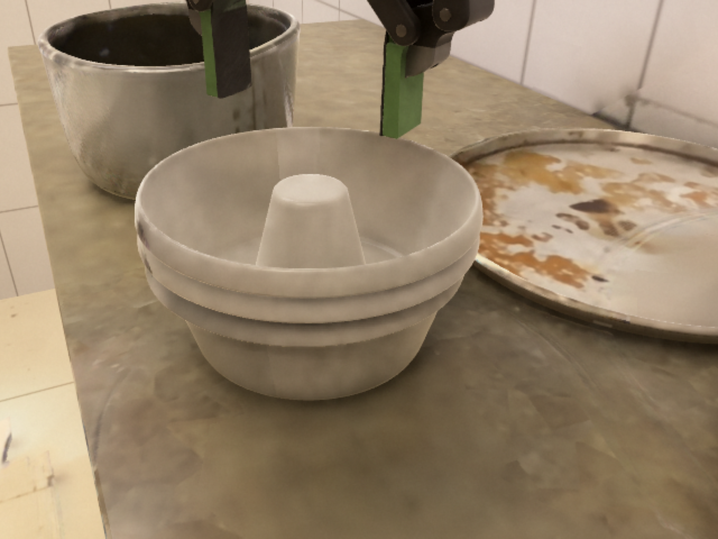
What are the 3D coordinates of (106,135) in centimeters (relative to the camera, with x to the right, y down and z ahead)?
(-19.6, -10.4, 51.2)

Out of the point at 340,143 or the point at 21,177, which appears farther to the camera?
the point at 21,177

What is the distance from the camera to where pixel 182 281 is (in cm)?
31.0

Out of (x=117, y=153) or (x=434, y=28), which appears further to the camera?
(x=117, y=153)

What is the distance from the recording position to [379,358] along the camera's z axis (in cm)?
34.6

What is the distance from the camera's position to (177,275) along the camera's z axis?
312mm

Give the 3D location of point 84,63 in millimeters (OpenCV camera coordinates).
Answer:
(-201, -151, 483)

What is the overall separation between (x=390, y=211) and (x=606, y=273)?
0.547 ft

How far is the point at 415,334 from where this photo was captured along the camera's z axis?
13.98 inches

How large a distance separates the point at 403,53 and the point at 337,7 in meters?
1.166

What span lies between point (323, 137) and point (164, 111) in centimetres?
13.2

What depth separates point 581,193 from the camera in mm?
593

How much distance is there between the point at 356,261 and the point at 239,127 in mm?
206

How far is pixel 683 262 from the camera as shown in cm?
49.9

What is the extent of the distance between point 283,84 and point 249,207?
0.517 ft

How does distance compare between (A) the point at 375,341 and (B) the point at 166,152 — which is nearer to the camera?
(A) the point at 375,341

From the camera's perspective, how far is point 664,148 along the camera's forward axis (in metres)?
0.665

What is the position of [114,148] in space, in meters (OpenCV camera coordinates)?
(-0.191, -0.094, 0.517)

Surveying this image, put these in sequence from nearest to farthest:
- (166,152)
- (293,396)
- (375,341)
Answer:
(375,341) → (293,396) → (166,152)

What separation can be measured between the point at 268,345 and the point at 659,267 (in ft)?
1.032

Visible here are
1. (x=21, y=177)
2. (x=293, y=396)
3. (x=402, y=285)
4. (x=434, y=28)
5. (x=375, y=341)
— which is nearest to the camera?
(x=434, y=28)

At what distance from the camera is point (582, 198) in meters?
0.585

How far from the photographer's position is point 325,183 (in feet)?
1.228
